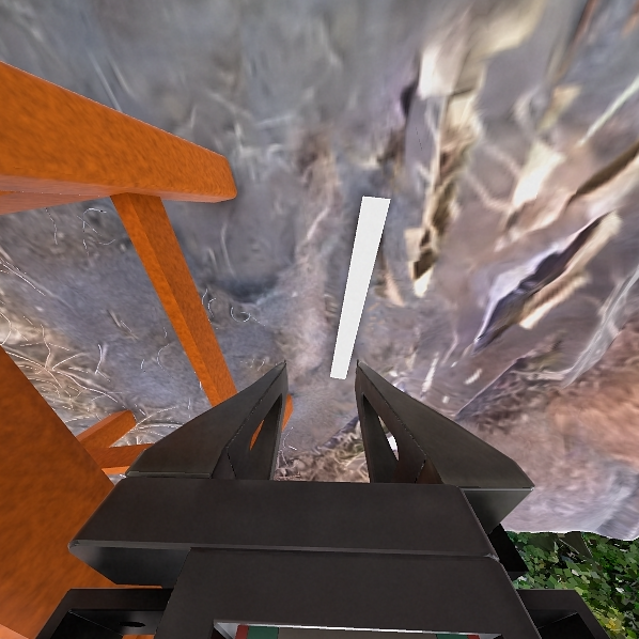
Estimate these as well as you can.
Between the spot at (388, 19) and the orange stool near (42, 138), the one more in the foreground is the orange stool near (42, 138).
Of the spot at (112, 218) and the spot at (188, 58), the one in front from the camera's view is the spot at (188, 58).
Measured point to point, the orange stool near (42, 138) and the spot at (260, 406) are 12 centimetres apart.
